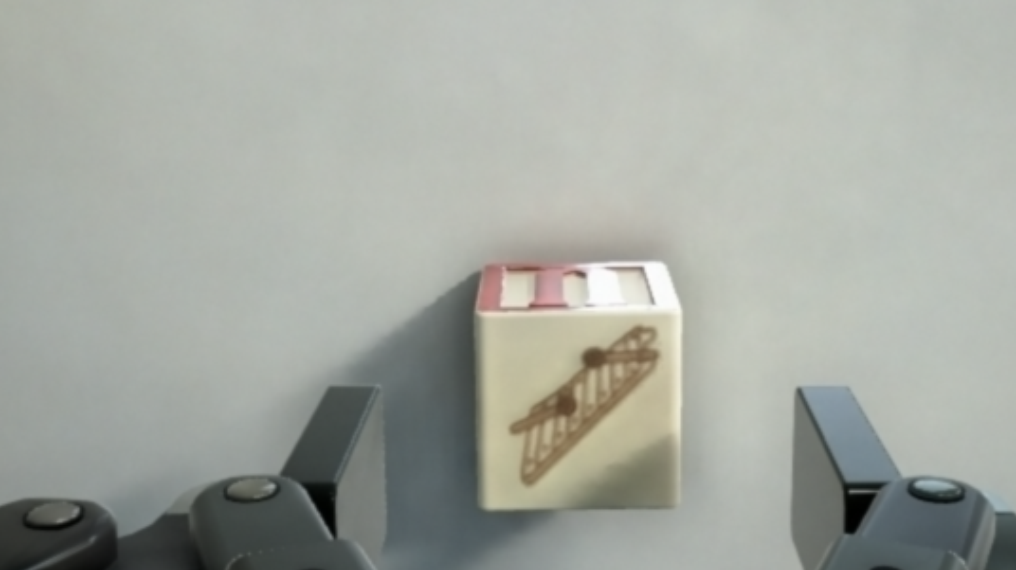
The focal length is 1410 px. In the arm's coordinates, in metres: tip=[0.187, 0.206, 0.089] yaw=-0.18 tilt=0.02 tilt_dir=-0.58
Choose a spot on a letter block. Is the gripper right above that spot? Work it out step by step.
Letter block: at (609, 430)
Where the gripper would land: (585, 416)
Gap right in the picture ≈ 0.003 m
Gap up in the picture ≈ -0.002 m
Picture right, in the arm's axes = (cos(yaw), sin(yaw)) = (cos(-0.18), sin(-0.18)) = (0.984, -0.179)
Picture up, in the arm's axes = (-sin(yaw), cos(yaw)) = (0.179, 0.984)
Move = gap right * picture right + gap up * picture up = 0.003 * (0.984, -0.179) + (-0.002) * (0.179, 0.984) = (0.003, -0.003) m
New position = tip + move = (0.187, 0.206) + (0.003, -0.003) = (0.190, 0.203) m
Length of the move = sqrt(0.003^2 + (-0.003)^2) = 0.004 m
Lined up (within 0.02 m)? 0.004 < 0.02, so yes
